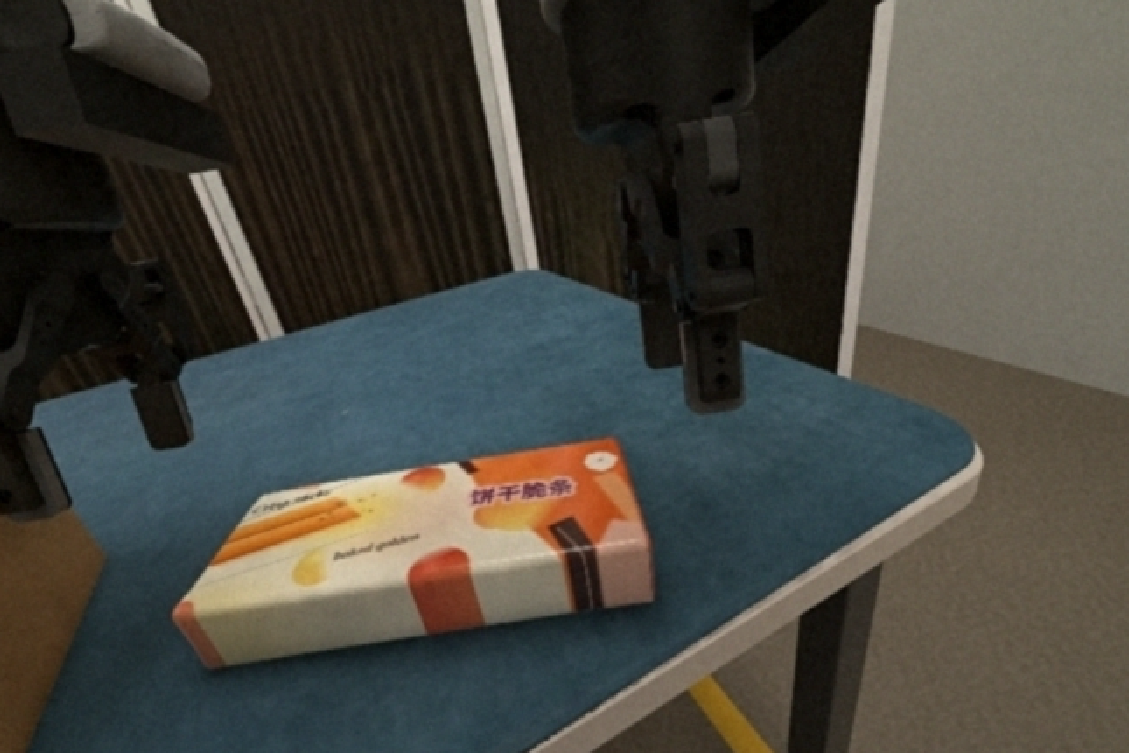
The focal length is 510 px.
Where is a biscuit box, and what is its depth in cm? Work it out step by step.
Location: (560, 538)
Opposite edges: (192, 586), (642, 518)
Span in the image = √((642 - 192)² + (586 - 518)²) = 455 px
True span ≈ 22.3 cm
Depth = focal length × true span / span in the image = 510 × 22.3 / 455 = 25.0 cm
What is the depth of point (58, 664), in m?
0.27
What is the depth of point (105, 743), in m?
0.23
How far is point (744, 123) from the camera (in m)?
0.16
